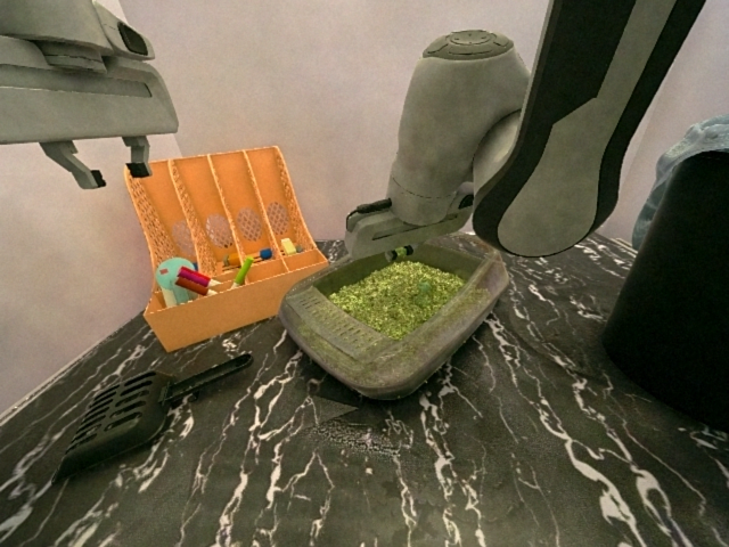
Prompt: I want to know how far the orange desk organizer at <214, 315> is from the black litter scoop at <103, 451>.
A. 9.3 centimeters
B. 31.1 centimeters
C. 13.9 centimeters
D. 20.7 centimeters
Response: D.

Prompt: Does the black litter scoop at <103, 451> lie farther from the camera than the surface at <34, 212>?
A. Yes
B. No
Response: B.

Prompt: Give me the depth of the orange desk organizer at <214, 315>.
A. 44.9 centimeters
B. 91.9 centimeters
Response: A.

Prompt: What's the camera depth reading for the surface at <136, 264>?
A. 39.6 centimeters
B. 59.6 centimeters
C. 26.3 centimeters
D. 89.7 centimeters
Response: B.

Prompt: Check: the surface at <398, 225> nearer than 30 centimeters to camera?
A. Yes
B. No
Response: B.

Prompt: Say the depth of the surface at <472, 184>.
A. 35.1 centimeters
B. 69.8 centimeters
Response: A.

